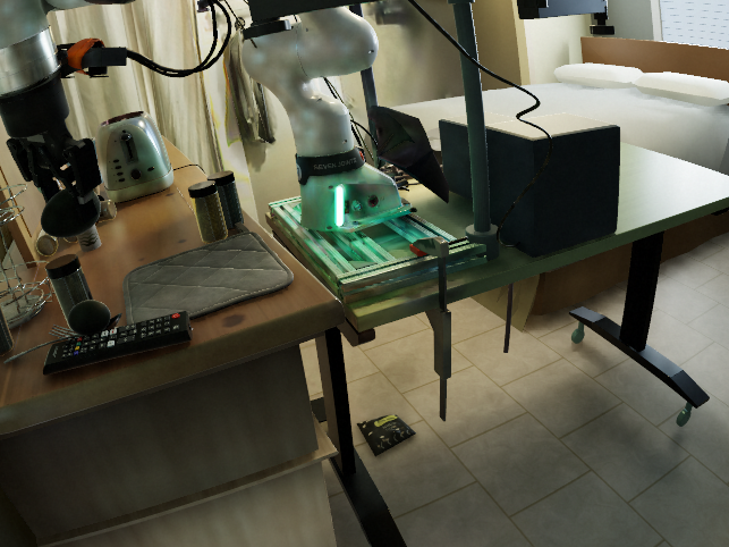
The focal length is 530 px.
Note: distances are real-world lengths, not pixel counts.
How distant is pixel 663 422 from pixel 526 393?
49.5cm

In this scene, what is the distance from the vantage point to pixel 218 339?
0.55 m

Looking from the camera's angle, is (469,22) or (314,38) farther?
(314,38)

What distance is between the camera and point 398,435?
1.60m

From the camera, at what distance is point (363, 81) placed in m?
1.21

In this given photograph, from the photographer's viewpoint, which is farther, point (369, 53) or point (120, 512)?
point (369, 53)

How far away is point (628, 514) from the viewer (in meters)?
1.24

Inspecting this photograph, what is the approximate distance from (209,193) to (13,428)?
44.0cm

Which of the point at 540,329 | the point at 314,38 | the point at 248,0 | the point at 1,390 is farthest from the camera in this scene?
the point at 540,329

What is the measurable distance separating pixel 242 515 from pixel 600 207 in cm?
82.6

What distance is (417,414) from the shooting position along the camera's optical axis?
5.640ft

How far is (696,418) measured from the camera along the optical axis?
152.3 centimetres

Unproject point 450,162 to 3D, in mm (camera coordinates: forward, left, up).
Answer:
(1260, -212, 263)

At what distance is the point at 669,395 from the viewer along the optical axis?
1.64m

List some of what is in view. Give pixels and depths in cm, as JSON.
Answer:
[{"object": "silver toaster", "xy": [143, 146], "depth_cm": 108.9}, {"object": "grey quilted mat", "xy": [145, 293], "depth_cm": 65.1}, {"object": "wire rack", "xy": [10, 308], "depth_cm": 66.1}]

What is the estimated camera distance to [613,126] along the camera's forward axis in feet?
2.97

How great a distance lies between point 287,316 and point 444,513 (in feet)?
3.32

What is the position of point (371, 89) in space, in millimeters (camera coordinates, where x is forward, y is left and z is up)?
(1215, -28, 432)
